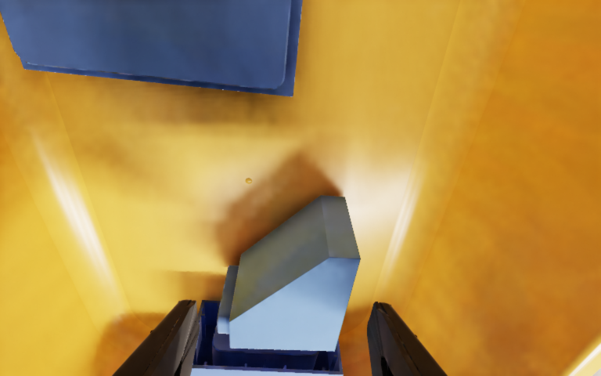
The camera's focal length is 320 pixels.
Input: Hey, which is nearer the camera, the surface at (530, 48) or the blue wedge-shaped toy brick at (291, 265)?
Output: The surface at (530, 48).
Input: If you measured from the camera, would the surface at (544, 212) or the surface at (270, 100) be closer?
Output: The surface at (544, 212).
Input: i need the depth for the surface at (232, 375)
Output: About 12.9 cm.
